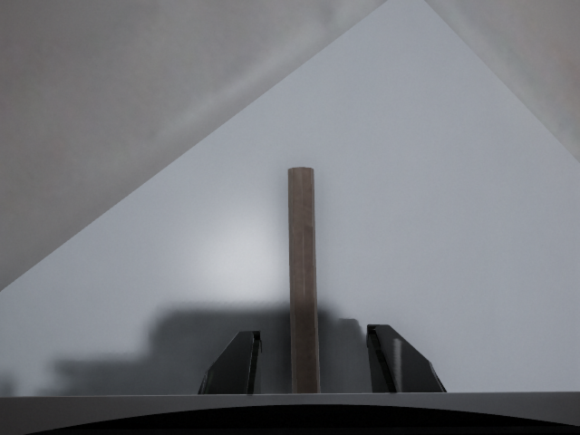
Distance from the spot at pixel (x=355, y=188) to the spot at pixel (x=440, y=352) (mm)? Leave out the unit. 51
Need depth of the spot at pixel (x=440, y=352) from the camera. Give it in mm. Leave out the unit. 153
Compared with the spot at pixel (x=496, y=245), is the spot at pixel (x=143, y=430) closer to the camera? yes
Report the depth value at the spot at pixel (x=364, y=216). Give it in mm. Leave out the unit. 155
